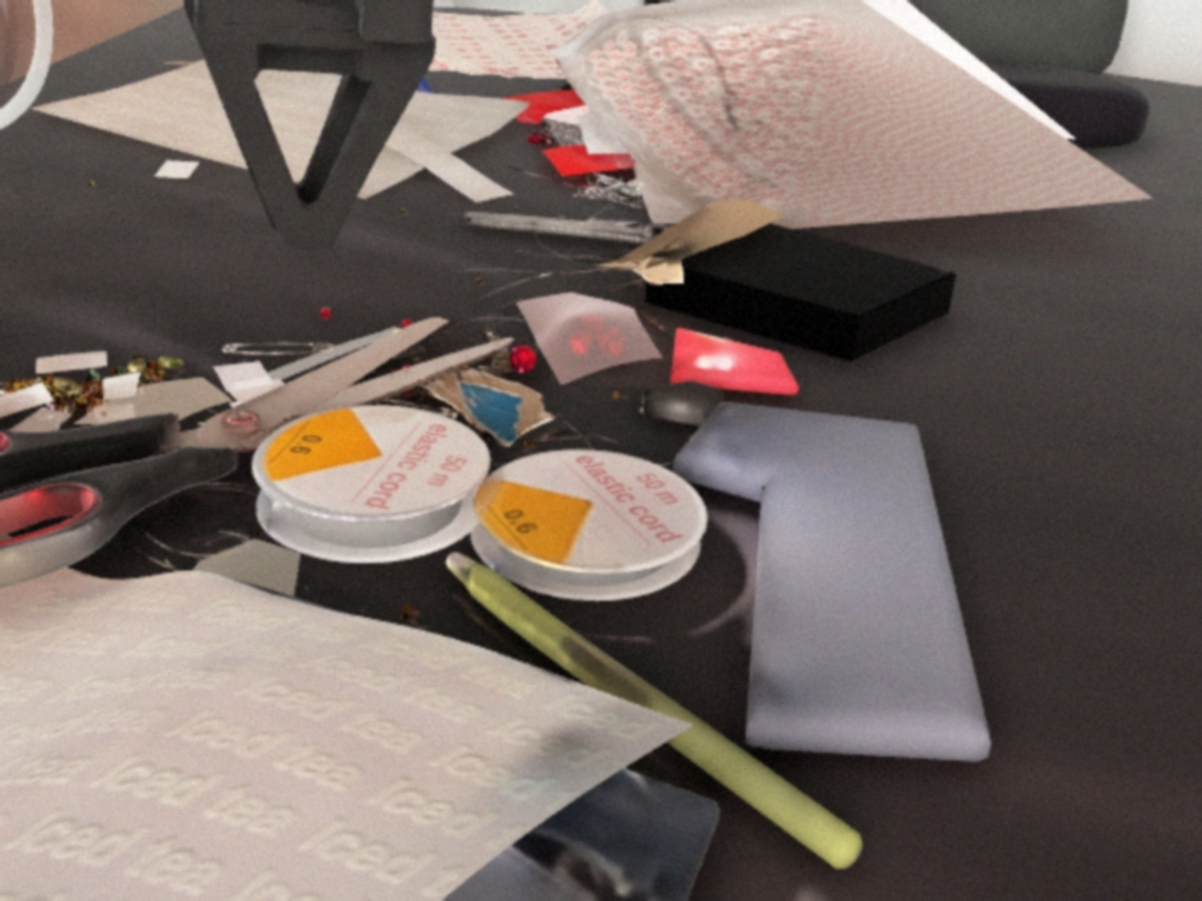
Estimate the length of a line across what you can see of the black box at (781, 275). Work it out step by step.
Actual span: about 11.2 cm
Edge pixels: (650, 238), (935, 320)
Span in pixels = sqrt((935 - 650)^2 + (320 - 238)^2) = 297 px
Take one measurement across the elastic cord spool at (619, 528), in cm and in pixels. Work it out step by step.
Actual span: about 6.0 cm
Edge pixels: (475, 512), (700, 537)
Span in pixels = sqrt((700 - 475)^2 + (537 - 512)^2) = 226 px
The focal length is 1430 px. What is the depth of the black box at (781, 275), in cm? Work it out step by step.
Distance = focal length * actual span / span in pixels = 1430 * 11.2 / 297 = 53.9 cm
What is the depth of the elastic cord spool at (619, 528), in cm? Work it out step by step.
Distance = focal length * actual span / span in pixels = 1430 * 6.0 / 226 = 38.0 cm
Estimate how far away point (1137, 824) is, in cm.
30.7
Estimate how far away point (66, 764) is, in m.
0.26
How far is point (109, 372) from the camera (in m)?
0.46
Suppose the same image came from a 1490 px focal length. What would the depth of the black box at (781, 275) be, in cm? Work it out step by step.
Distance = focal length * actual span / span in pixels = 1490 * 11.2 / 297 = 56.2 cm
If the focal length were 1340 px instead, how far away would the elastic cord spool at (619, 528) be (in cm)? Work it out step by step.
Distance = focal length * actual span / span in pixels = 1340 * 6.0 / 226 = 35.6 cm
